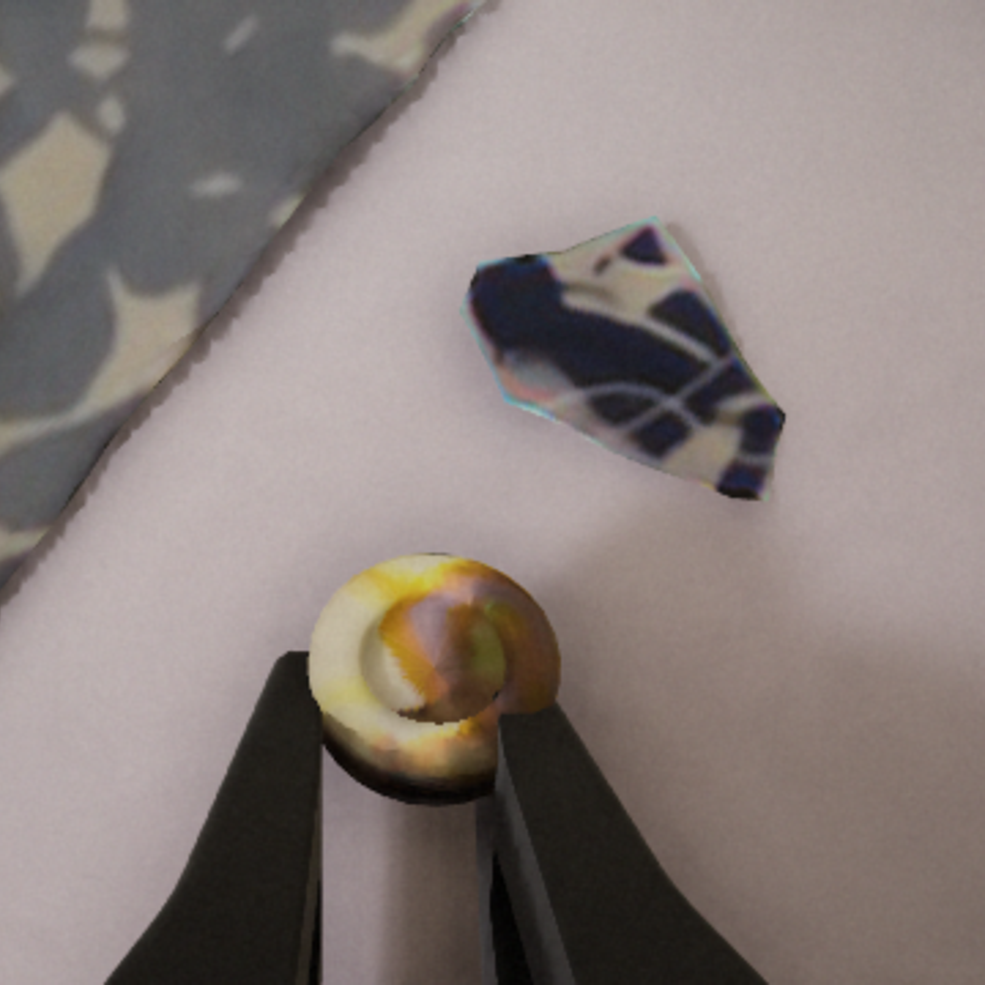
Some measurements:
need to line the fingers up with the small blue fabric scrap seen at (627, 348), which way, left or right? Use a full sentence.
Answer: To reach the small blue fabric scrap seen at (627, 348), the hand has to go right.
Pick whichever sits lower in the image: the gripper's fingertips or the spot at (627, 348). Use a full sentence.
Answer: The gripper's fingertips are lower in the image.
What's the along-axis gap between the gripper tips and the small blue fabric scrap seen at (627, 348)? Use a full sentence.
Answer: The remaining forward travel before the fingers are even with the small blue fabric scrap seen at (627, 348) is 40 millimeters.
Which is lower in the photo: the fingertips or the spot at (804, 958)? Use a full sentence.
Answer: In the photo, the spot at (804, 958) appears lower than the fingertips.
